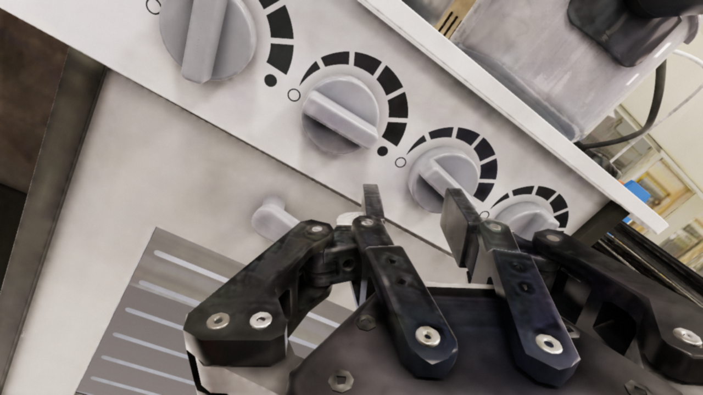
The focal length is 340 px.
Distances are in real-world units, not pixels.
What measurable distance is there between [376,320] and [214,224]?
161 millimetres

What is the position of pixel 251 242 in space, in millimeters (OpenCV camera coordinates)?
(-66, 29, 224)

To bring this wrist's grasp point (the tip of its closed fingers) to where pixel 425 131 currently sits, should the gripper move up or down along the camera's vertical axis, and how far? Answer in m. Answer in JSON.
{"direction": "up", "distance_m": 0.040}

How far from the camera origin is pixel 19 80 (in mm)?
403

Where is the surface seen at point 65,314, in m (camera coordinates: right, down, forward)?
(-0.205, 0.084, 0.244)

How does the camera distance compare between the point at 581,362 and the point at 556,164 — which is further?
the point at 556,164

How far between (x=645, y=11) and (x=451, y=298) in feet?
0.588

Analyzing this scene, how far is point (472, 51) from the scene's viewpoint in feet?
0.690

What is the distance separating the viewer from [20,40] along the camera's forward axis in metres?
0.383

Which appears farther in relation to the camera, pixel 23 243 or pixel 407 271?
pixel 23 243

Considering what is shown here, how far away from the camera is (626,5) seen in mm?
171

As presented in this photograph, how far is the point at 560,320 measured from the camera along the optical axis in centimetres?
7.7

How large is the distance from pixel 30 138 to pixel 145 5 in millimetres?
429

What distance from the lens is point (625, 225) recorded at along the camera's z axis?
403 mm

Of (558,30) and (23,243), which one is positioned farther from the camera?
(23,243)

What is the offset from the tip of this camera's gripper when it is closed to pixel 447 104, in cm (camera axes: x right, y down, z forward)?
(2.3, -5.4, 1.5)

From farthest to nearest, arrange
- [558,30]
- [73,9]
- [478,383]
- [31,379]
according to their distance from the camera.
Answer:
[31,379] > [558,30] > [73,9] > [478,383]

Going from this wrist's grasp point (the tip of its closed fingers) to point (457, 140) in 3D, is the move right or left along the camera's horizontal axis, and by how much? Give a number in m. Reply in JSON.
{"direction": "right", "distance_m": 0.032}

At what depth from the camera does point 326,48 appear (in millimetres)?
166

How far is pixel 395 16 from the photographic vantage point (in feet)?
0.488

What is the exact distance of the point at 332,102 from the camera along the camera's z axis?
16.3cm

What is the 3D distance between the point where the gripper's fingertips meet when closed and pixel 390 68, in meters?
0.070

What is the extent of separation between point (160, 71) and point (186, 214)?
0.280 feet

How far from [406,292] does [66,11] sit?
187 millimetres

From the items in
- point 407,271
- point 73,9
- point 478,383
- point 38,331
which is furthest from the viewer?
point 38,331

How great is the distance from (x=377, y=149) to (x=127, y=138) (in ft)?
0.450

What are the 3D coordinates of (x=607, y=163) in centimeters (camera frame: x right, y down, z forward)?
(34.6, -4.6, 46.0)
